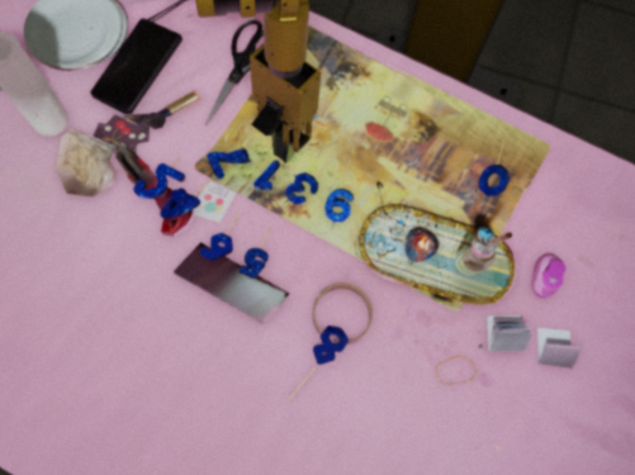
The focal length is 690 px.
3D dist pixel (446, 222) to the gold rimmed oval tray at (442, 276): 8.5 centimetres
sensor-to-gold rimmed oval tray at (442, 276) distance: 104.5 centimetres
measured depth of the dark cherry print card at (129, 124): 110.9 centimetres
